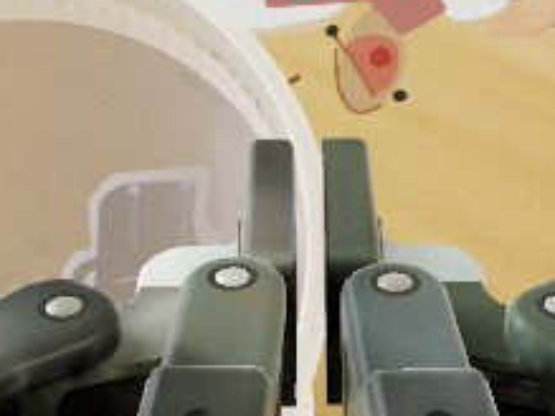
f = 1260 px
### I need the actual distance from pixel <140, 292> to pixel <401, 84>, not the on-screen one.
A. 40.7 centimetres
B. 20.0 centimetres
B.

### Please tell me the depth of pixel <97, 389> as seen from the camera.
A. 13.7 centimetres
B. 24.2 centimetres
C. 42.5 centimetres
A.

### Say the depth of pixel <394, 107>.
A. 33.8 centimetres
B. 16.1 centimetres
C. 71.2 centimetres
A.

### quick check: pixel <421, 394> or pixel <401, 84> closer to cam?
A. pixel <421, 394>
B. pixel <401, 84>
A.

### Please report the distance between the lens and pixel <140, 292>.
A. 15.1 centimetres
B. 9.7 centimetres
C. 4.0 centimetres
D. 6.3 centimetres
A.

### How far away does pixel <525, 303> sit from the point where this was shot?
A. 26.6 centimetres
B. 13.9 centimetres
B.

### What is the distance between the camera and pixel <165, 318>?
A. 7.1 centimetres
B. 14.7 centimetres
B.

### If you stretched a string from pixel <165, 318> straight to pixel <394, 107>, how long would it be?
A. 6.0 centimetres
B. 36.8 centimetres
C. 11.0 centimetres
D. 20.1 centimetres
D.

